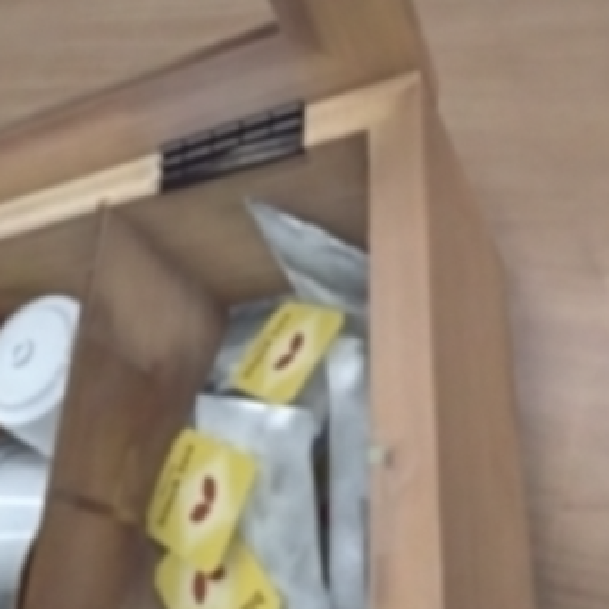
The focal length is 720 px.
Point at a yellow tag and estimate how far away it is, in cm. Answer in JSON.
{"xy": [300, 329], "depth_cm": 16.5}
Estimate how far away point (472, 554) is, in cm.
12.3
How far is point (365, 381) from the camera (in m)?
0.154
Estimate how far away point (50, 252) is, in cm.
18.6
